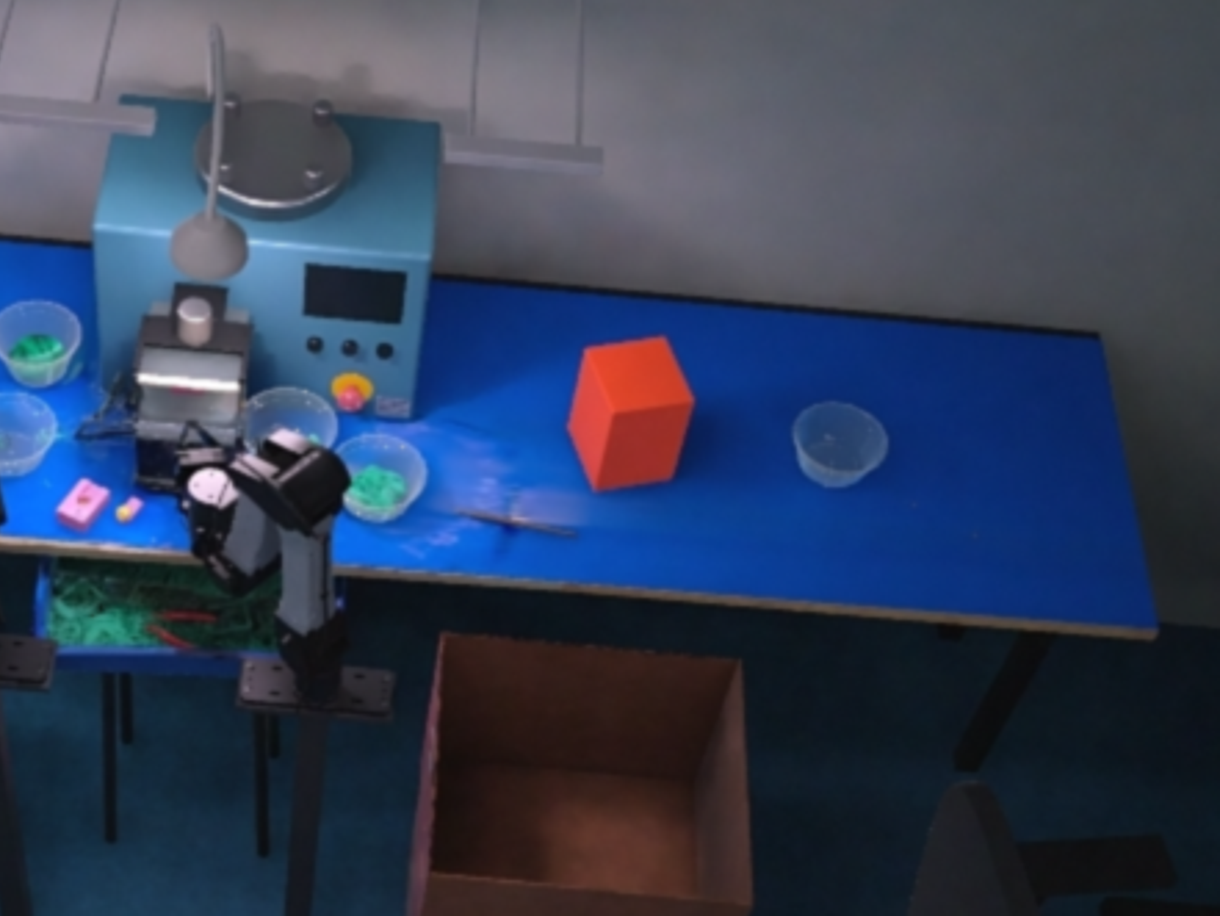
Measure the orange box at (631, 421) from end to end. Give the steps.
Physical size ≈ 20.8 cm
Opposite edges: (619, 343), (642, 483)
Apparent size = √((642 − 619)² + (483 − 343)²) = 142 px
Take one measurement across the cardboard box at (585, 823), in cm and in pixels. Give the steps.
Physical size ≈ 45.8 cm
Opposite edges: (418, 808), (749, 838)
Apparent size = √((749 − 418)² + (838 − 808)²) = 332 px
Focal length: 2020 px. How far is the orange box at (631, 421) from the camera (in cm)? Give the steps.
Distance from the camera = focal length × physical size / apparent size = 2020 × 20.8 / 142 = 295.9 cm
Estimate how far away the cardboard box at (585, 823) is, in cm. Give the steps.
Distance from the camera = focal length × physical size / apparent size = 2020 × 45.8 / 332 = 278.7 cm
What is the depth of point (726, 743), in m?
2.92
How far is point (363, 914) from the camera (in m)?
3.36
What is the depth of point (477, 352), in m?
3.09
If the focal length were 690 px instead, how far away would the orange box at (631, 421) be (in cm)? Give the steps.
Distance from the camera = focal length × physical size / apparent size = 690 × 20.8 / 142 = 101.1 cm
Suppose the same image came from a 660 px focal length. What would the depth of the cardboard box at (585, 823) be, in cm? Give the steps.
Distance from the camera = focal length × physical size / apparent size = 660 × 45.8 / 332 = 91.0 cm
